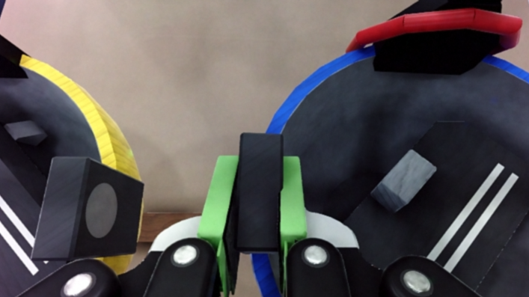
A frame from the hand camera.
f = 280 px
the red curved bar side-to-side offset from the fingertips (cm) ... right 8.6
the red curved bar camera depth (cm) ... 10.1
